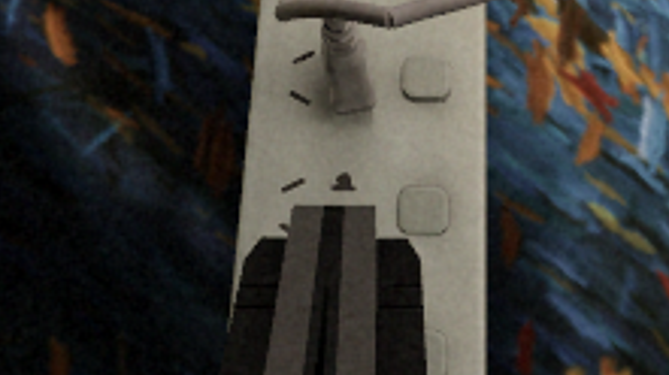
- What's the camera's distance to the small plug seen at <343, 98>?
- It's 245 millimetres away.
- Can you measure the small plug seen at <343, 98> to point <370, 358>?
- Just about 143 millimetres.
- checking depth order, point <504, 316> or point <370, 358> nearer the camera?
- Point <370, 358>, by the look of it.
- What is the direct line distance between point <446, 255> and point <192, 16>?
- The distance is about 133 millimetres.
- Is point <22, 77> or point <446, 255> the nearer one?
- Point <446, 255> is in front.
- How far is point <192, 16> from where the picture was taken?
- Its depth is about 303 millimetres.
